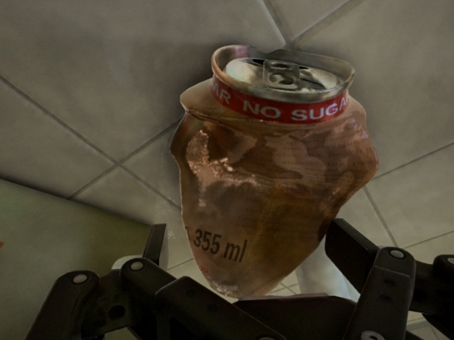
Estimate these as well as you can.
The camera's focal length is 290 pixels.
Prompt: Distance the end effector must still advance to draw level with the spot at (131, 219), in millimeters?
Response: 44

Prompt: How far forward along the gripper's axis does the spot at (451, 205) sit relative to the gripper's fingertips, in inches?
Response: 1.4

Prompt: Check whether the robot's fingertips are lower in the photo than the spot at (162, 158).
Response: yes

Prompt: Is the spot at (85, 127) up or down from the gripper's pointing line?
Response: up

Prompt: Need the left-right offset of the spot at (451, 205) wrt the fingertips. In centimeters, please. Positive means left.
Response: -16.3

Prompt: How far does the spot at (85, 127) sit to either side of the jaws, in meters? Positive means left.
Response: 0.084

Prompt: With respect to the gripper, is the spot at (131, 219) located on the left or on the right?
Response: left

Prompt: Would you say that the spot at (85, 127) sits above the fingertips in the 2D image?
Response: yes

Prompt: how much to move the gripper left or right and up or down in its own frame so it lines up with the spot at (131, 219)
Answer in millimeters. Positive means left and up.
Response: [73, -11]

